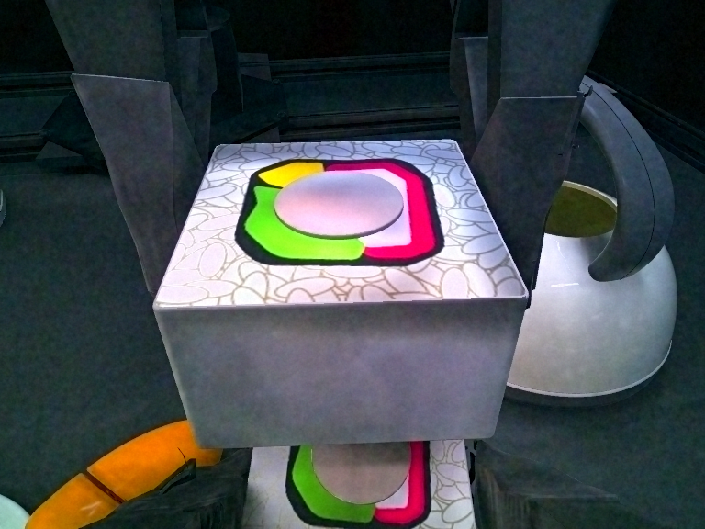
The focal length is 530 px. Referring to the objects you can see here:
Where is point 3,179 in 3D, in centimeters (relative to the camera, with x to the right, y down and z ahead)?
(-27.1, -6.6, 41.0)

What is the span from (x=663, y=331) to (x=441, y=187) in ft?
0.661

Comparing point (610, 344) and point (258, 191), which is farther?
point (610, 344)

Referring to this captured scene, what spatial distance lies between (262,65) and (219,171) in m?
0.560

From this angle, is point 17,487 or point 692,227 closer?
point 17,487

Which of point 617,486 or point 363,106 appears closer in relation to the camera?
point 617,486

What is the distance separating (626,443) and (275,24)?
556mm

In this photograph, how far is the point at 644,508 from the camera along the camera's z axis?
0.651 ft

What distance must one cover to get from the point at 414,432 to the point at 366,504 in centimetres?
2.8

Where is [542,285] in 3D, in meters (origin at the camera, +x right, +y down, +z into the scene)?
(0.077, 0.008, 0.214)

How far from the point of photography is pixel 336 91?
1.896 feet

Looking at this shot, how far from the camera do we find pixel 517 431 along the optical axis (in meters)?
0.226

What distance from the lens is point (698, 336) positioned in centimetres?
27.2

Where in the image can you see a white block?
[391,235]

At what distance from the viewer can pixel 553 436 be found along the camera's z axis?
223 millimetres

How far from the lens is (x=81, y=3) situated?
0.228 feet

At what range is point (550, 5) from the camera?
0.073m

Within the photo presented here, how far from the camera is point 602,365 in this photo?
21.7 cm
